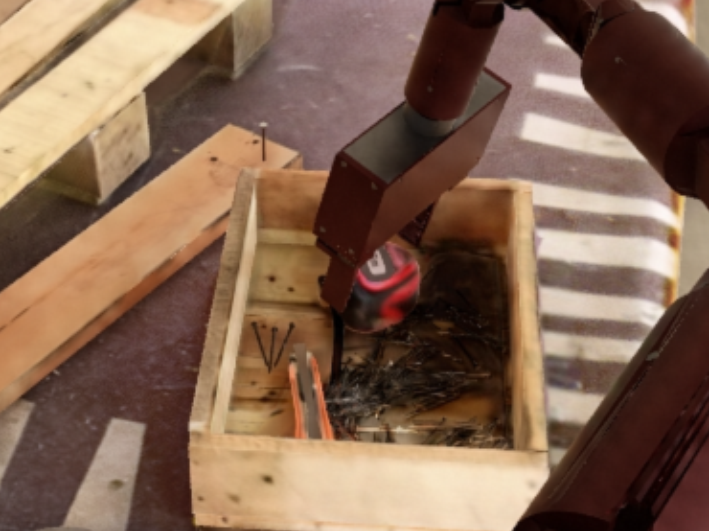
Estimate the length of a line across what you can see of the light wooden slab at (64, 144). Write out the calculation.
True size ≈ 12.9 cm
Opposite edges: (17, 84), (106, 197)
Size in pixels = √((106 - 17)² + (197 - 84)²) = 144 px
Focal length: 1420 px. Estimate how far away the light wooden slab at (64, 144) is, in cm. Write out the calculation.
Distance from the camera = focal length · true size / size in pixels = 1420 · 12.9 / 144 = 127.2 cm
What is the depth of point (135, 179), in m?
1.34
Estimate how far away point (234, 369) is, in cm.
110.9
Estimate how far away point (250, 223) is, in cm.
114.9
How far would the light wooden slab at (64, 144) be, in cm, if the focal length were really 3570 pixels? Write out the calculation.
Distance from the camera = focal length · true size / size in pixels = 3570 · 12.9 / 144 = 319.8 cm
